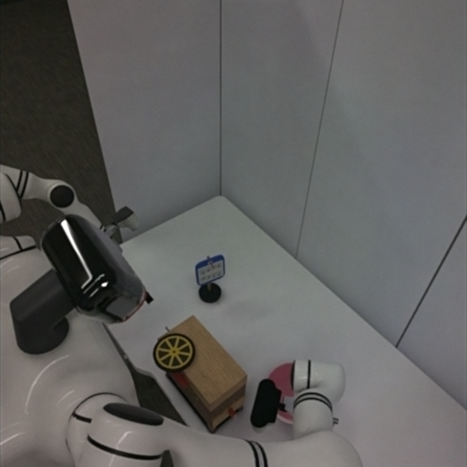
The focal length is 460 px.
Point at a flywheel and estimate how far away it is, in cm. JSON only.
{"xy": [176, 346], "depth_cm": 104.5}
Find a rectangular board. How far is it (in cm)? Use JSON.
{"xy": [203, 269], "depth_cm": 127.3}
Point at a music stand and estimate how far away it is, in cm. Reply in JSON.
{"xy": [204, 293], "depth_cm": 137.4}
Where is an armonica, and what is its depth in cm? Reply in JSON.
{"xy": [211, 368], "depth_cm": 101.5}
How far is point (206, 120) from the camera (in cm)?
146.6
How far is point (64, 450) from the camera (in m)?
0.540
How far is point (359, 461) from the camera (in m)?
0.560
